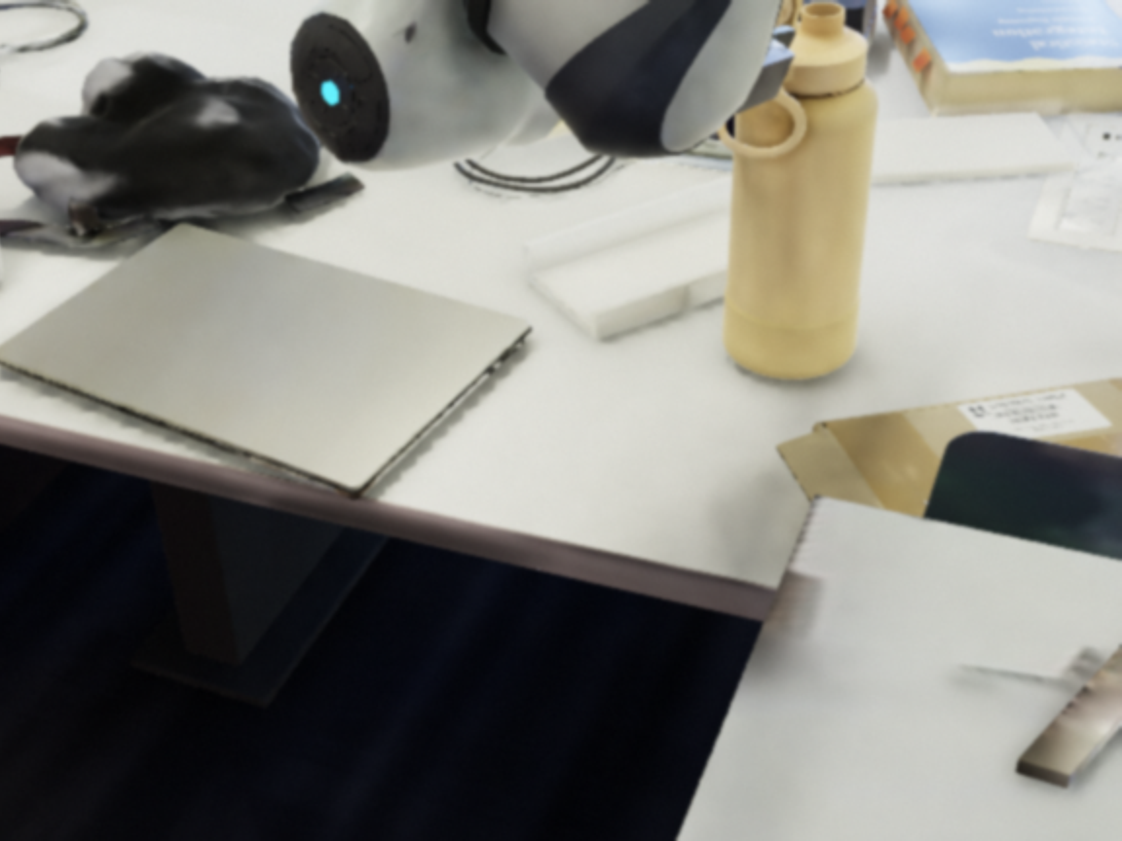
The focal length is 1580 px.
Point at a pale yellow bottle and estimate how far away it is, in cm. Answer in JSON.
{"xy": [797, 285], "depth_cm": 105.8}
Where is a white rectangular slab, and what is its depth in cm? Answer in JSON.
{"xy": [951, 152], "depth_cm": 133.9}
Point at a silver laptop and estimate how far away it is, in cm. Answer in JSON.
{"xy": [246, 320], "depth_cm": 120.1}
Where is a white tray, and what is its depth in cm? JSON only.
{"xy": [667, 232], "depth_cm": 127.2}
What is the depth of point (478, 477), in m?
1.05
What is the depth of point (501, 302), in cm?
122.4
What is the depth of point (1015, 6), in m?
1.49
